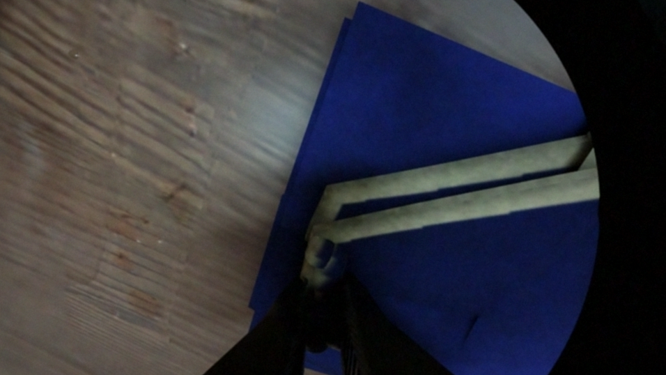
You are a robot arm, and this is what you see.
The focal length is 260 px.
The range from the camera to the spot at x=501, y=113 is 78 millimetres.
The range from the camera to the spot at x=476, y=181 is 81 millimetres.
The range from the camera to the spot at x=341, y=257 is 93 millimetres.
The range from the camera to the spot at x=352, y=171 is 93 millimetres.
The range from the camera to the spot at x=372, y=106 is 83 millimetres.
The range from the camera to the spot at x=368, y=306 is 72 millimetres.
